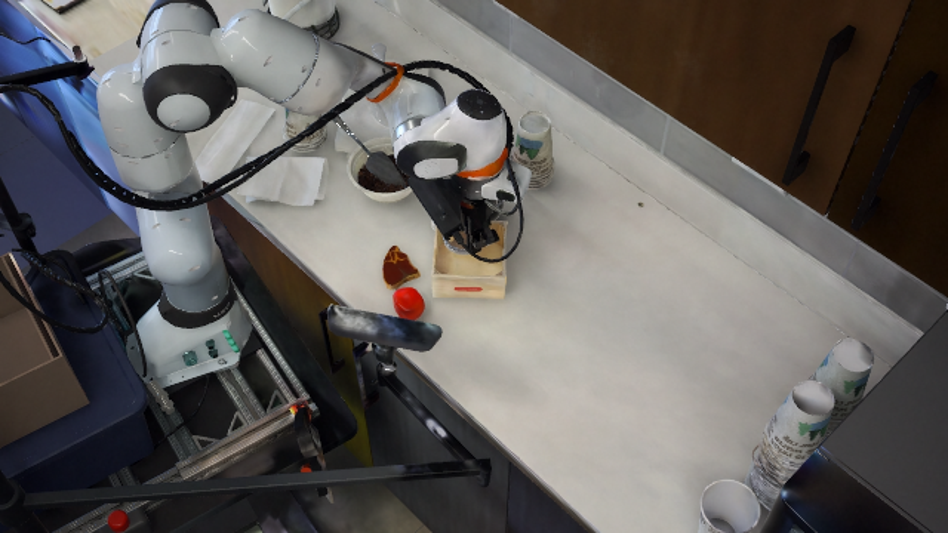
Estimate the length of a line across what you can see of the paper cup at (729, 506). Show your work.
Actual size ≈ 9.2 cm
Edge pixels: (701, 506), (759, 506)
Apparent size = 759 - 701 = 58 px
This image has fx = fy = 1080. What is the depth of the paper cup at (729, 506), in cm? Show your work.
Depth = focal length × actual size / apparent size = 1080 × 9.2 / 58 = 171.3 cm
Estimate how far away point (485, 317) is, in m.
1.96
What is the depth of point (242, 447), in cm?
185.8
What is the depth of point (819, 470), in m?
1.28
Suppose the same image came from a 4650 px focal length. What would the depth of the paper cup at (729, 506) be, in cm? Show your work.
Depth = focal length × actual size / apparent size = 4650 × 9.2 / 58 = 737.6 cm
